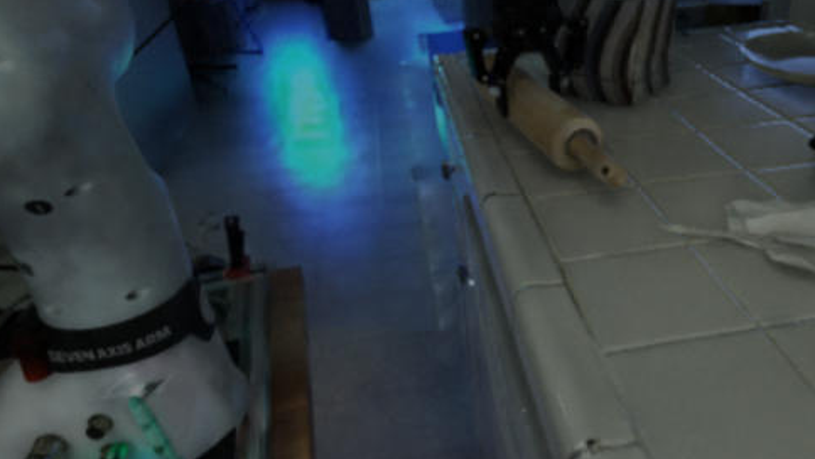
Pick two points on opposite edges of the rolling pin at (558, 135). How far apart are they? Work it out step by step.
Actual size ≈ 5.5 cm
Edges: (546, 154), (578, 109)
Size in the image = √((578 - 546)² + (154 - 109)²) = 55 px
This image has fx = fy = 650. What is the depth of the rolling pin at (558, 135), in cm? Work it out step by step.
Distance from the camera = focal length × actual size / size in the image = 650 × 5.5 / 55 = 65.0 cm
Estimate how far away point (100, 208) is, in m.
0.435
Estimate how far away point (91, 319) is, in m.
0.470
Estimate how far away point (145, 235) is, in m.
0.473
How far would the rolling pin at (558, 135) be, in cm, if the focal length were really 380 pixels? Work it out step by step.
Distance from the camera = focal length × actual size / size in the image = 380 × 5.5 / 55 = 38.0 cm
